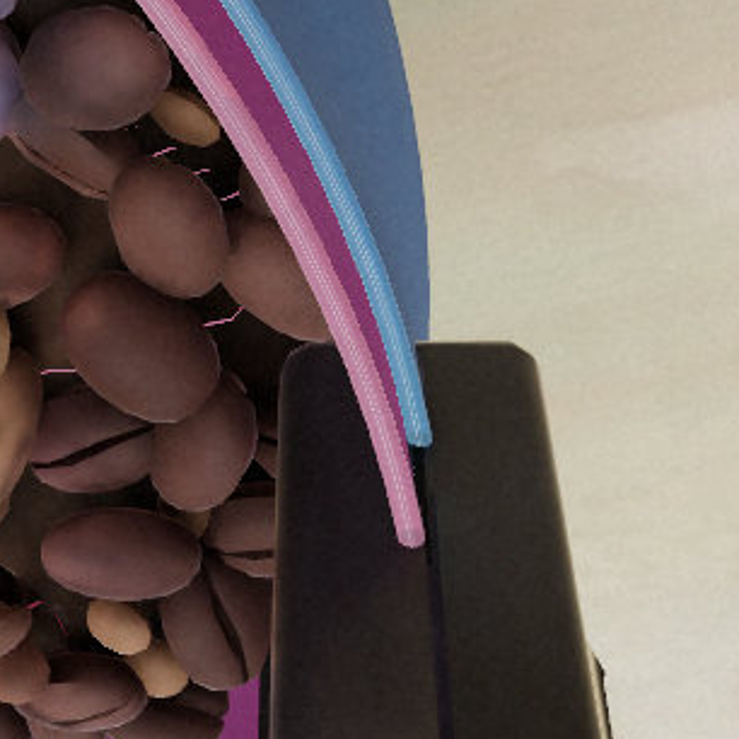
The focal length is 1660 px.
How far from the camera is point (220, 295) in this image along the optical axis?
0.10 metres

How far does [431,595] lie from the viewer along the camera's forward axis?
6.8 centimetres

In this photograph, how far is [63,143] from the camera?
3.70 inches

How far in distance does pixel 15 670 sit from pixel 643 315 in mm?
97

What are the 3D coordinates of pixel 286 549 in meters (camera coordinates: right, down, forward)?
(-0.004, 0.008, 0.071)

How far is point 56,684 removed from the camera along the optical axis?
0.373 ft

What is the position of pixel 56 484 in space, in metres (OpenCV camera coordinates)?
(-0.020, 0.008, 0.108)

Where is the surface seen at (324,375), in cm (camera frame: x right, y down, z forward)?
(-0.2, 0.0, 7.9)

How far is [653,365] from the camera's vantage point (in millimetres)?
191

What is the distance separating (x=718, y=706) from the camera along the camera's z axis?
0.22 m

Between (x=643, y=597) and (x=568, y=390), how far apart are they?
0.109 feet

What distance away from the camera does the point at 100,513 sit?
0.11 metres

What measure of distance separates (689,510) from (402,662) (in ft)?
0.47

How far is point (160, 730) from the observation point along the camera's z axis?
0.12m

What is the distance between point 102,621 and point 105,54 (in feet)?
0.13

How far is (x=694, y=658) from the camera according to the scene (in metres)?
0.22
